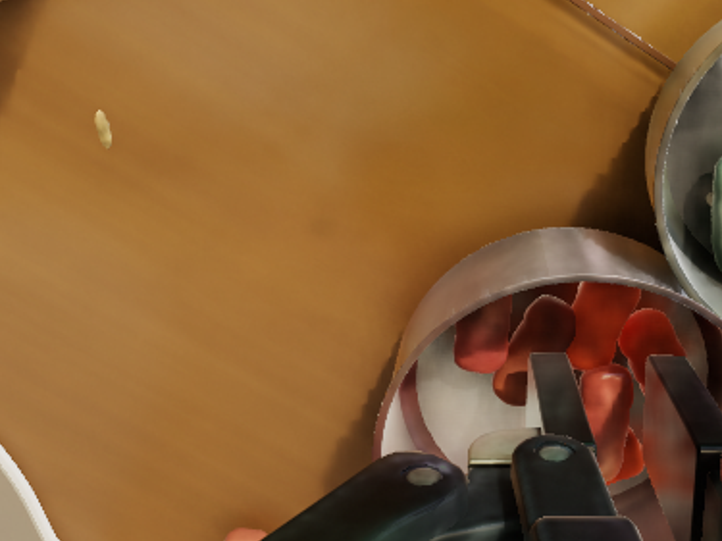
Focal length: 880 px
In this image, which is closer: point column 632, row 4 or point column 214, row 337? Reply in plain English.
I'd say point column 632, row 4.
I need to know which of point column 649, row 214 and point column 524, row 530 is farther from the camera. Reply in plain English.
My answer is point column 649, row 214.
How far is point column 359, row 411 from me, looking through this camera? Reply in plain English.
Roughly 7.5 inches.
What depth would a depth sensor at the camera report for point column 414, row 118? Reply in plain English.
Around 6.6 inches.
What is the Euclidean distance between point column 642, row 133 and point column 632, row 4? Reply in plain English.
They're about 1.0 inches apart.
